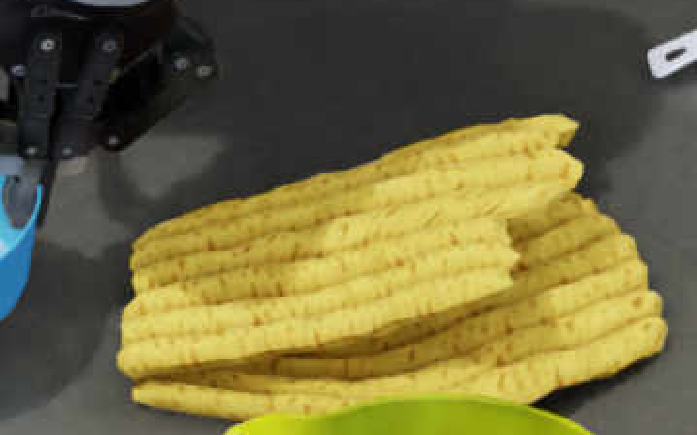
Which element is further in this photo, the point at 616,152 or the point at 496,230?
the point at 616,152

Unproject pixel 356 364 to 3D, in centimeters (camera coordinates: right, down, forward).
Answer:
(0.3, 6.0, 194.4)

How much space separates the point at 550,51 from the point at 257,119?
134 millimetres

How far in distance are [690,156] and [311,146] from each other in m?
0.163

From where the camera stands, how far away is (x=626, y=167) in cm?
204.4

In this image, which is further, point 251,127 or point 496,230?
point 251,127

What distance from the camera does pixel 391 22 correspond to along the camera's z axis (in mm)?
2126

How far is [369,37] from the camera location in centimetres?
211.9

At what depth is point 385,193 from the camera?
1966 millimetres

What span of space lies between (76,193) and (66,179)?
0.010 metres

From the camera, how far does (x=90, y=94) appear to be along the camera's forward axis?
1888mm

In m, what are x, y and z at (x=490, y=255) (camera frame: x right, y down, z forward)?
(0.056, 0.015, 1.899)

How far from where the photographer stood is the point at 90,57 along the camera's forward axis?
1.877 metres

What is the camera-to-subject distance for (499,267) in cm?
189.4

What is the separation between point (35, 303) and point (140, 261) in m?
0.054

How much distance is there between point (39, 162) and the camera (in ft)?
6.279

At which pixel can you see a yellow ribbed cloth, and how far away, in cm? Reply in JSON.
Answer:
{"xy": [433, 301], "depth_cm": 189.5}
